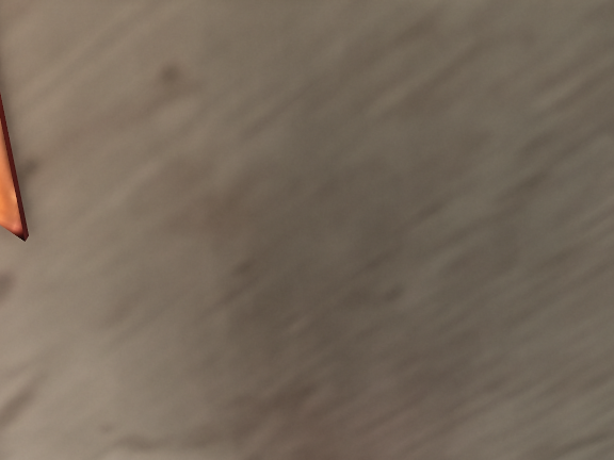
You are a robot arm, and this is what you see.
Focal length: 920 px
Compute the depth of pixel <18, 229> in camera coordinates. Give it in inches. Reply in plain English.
4.0 inches.

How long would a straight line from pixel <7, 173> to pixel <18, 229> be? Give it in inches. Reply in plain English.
It's about 0.3 inches.

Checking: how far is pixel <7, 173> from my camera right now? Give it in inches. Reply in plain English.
It's 3.9 inches away.

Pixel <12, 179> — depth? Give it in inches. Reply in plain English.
I'd estimate 3.9 inches.

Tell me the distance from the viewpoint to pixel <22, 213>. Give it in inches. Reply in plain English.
4.1 inches, roughly.

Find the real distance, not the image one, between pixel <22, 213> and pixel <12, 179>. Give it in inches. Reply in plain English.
~0.2 inches

